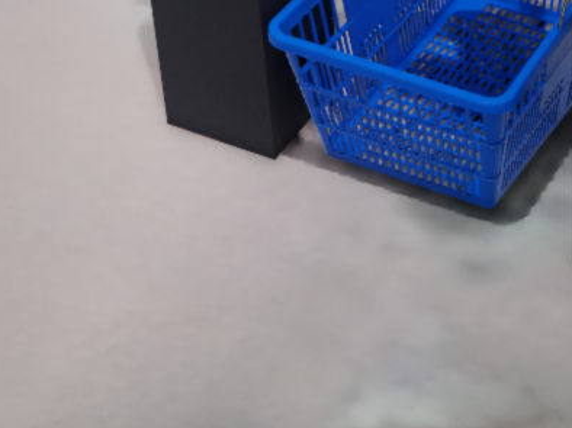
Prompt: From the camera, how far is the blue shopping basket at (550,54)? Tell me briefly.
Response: Close to 2.71 m.

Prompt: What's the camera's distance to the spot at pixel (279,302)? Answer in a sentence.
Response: It's 2.73 m away.

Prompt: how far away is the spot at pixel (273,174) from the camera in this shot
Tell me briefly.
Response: 2.88 m.

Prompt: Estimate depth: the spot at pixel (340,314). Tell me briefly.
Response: Close to 2.71 m.

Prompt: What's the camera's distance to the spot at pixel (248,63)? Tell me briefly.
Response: Depth: 2.81 m.

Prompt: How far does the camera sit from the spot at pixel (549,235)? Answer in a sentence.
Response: I'd estimate 2.78 m.

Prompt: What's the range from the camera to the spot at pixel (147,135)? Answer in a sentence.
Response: The depth is 2.94 m.

